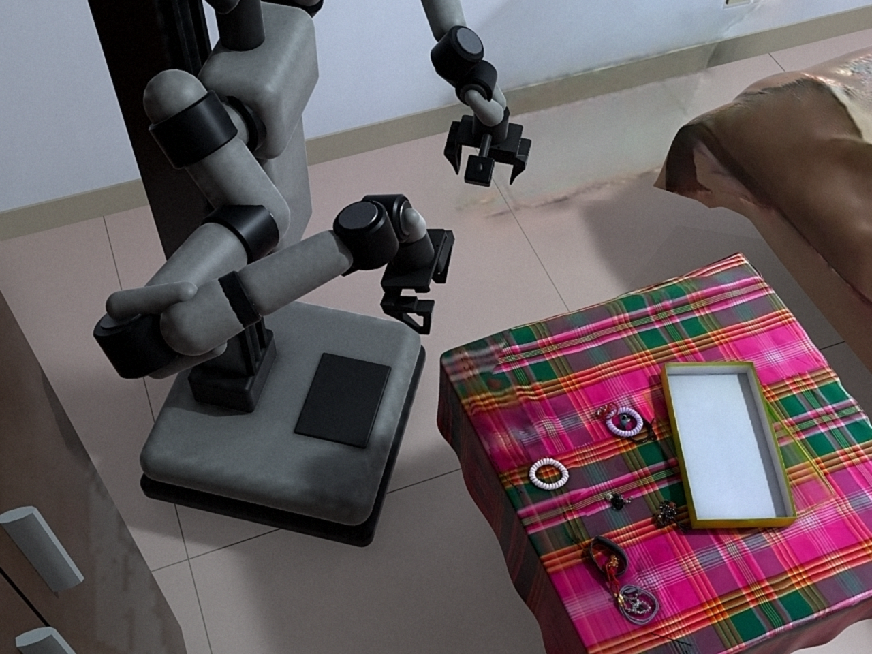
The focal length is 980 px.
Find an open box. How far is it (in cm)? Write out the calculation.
Location: (742, 447)
Endpoints: (677, 455), (775, 434)
Apparent span = sqrt((775 - 677)^2 + (455 - 434)^2) = 100 px
True span: about 16.5 cm
Depth = focal length * true span / apparent span = 980 * 16.5 / 100 = 161.7 cm
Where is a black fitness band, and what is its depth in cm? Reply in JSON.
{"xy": [605, 544], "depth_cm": 145.4}
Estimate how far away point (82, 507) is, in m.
1.145
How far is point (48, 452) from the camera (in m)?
1.031
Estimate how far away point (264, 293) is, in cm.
108.5
